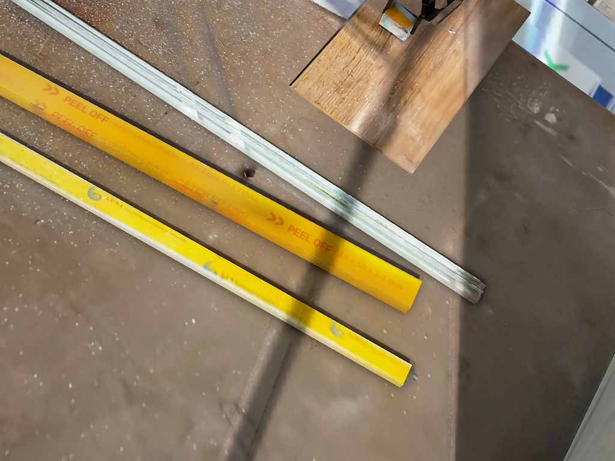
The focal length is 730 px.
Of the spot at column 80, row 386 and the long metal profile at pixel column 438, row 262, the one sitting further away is the long metal profile at pixel column 438, row 262.
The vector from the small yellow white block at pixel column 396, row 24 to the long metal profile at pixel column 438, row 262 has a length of 0.385 m.
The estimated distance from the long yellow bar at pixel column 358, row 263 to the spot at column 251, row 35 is 0.448 m.
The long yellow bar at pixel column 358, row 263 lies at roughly 1.092 m from the camera.
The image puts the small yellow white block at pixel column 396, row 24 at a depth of 1.157 m.
